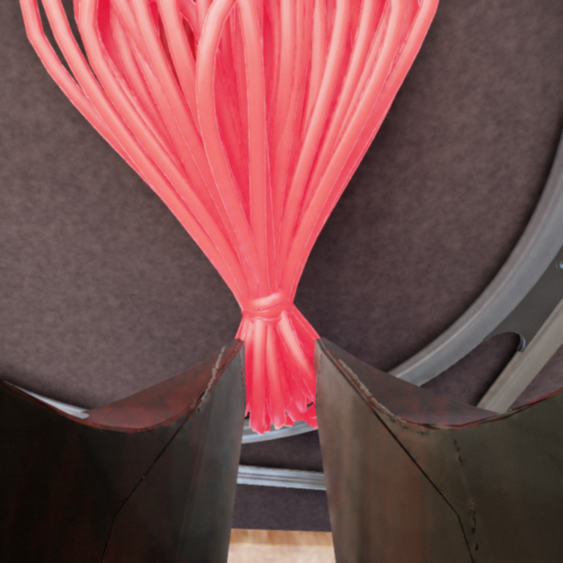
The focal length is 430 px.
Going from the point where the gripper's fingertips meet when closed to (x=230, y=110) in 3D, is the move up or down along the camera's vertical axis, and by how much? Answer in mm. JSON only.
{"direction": "up", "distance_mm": 53}

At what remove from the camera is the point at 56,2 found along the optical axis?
0.091 meters

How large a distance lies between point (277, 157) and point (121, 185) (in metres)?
0.062

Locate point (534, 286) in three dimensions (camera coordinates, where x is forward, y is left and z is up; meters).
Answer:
(0.160, -0.093, -0.002)

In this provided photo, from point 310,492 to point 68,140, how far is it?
0.212m

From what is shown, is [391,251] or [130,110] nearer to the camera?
[130,110]

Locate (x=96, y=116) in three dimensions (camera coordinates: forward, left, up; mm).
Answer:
(105, 45, 40)

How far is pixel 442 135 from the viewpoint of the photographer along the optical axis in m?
0.135

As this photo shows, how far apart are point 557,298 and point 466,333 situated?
35 mm

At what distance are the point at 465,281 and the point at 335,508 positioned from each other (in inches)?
4.23

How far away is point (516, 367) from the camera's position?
0.183 metres

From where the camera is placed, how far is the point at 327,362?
3.69 inches

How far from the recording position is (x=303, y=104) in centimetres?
10.2

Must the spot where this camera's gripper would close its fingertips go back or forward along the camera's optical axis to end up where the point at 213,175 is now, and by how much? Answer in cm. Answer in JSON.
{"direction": "back", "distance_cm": 2.1}

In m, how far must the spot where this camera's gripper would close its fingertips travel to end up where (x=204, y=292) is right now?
0.055

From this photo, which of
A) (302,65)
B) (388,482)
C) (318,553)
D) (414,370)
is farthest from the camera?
(318,553)

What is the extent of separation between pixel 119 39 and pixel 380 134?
0.077 m

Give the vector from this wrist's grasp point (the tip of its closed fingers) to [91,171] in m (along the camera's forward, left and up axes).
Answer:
(0.018, 0.059, 0.049)

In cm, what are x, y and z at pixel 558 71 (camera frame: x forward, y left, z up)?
(12.6, -8.0, 6.1)

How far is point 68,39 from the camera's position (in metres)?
0.093

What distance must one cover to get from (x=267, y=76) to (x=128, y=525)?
3.70 inches

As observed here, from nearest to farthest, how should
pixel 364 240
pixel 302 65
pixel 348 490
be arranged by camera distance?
pixel 348 490, pixel 302 65, pixel 364 240

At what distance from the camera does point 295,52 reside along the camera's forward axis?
95mm

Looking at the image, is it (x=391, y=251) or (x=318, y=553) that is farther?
(x=318, y=553)

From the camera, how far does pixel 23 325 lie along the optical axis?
170 millimetres

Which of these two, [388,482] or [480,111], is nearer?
[388,482]

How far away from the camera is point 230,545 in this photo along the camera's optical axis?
0.350 m
